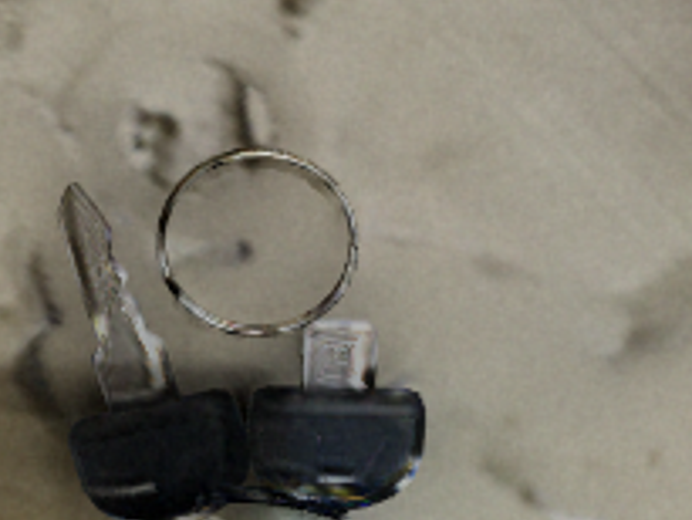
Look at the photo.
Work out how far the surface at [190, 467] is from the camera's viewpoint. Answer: 13.0 cm
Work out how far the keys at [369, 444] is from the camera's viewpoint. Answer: 13.1 cm
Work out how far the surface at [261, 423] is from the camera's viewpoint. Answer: 12.8 cm
